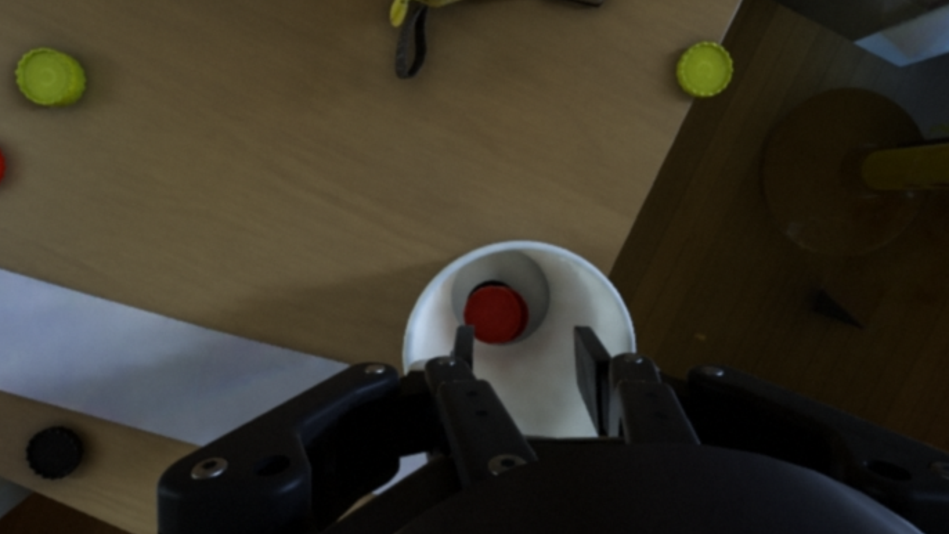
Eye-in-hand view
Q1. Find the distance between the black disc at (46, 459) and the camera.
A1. 297 mm

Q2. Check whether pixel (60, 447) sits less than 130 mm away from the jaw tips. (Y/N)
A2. N

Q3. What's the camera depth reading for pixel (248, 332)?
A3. 299 mm

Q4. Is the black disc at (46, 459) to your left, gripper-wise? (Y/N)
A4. Y

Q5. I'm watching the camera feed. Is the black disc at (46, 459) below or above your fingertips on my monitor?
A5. below

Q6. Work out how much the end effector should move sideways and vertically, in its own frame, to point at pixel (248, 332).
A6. left: 160 mm and down: 29 mm

